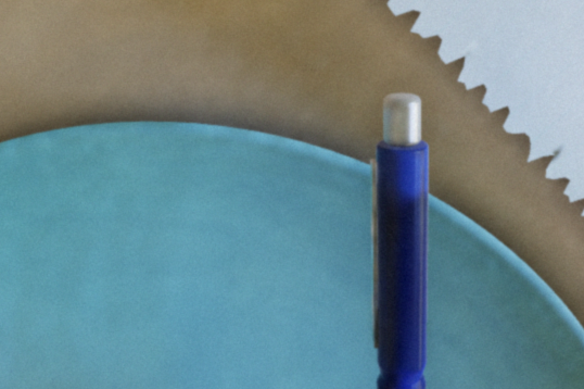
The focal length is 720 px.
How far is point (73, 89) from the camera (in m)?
0.192
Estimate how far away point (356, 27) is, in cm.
18.6
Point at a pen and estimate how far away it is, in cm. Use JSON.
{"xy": [404, 323], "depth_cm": 13.9}
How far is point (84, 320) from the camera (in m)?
0.206
